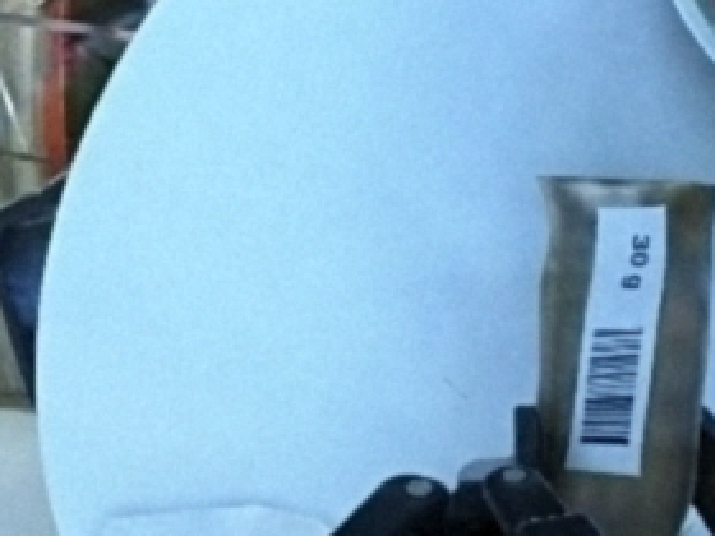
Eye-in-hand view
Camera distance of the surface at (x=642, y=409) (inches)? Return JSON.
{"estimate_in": 5.2}
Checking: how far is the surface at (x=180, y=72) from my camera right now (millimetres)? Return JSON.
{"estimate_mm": 200}
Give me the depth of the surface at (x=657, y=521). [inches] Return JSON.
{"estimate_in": 5.3}
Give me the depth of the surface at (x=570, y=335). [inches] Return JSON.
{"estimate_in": 5.2}
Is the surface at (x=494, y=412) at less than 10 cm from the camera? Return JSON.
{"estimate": false}
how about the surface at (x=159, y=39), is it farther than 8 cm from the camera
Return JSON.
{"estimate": true}
